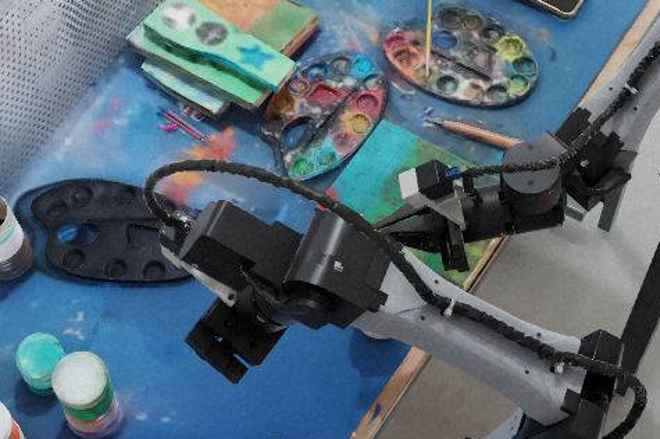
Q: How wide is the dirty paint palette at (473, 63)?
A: ~0.7 feet
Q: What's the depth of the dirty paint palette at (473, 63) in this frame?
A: ~5.5 feet
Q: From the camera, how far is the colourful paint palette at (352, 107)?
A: ~5.5 feet
